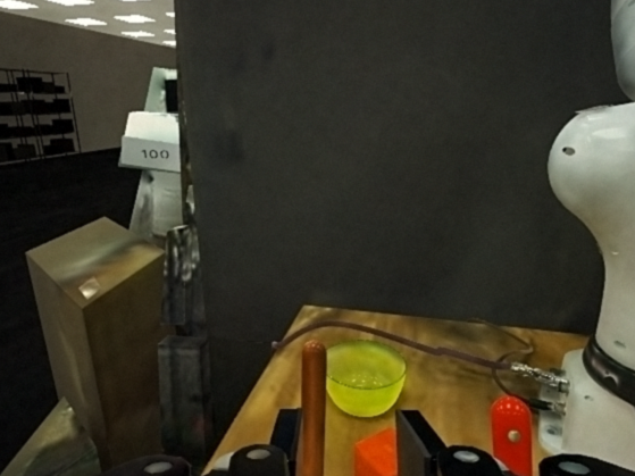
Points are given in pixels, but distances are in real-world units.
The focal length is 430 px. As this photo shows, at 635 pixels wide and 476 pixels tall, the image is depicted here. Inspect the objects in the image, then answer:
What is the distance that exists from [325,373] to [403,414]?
86 mm

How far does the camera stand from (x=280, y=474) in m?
0.076

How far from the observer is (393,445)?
44.3cm

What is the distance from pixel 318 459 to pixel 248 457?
135mm

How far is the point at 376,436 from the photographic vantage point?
1.494 ft

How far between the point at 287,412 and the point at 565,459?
7.0cm

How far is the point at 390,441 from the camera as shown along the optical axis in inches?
17.67

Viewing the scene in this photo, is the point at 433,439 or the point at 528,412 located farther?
the point at 528,412

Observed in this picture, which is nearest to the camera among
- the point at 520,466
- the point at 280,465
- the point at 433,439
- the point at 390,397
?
the point at 280,465

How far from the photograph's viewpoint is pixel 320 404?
8.05 inches

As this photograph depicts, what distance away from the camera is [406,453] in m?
0.113

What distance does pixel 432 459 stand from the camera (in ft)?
0.310

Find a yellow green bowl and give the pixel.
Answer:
(367, 372)

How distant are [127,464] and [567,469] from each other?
0.083 metres

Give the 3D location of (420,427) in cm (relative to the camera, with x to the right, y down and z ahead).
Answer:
(2.7, 5.1, 11.3)

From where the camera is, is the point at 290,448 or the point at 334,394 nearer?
the point at 290,448

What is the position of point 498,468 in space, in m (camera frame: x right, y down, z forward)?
(0.034, 0.044, 0.081)

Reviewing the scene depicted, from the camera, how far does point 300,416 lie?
0.122 m
